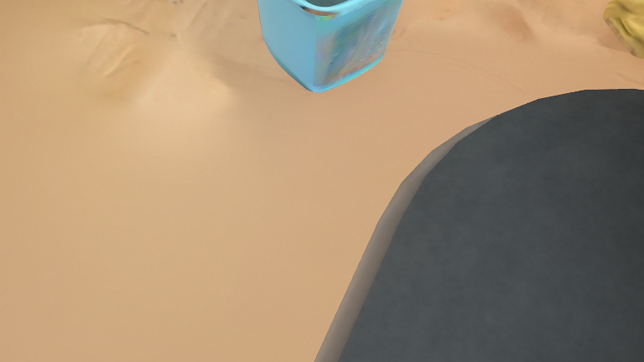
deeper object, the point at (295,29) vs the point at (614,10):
point at (614,10)
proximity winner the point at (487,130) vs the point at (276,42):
point at (487,130)
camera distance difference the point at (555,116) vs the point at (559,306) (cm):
6.9
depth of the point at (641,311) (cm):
28.0
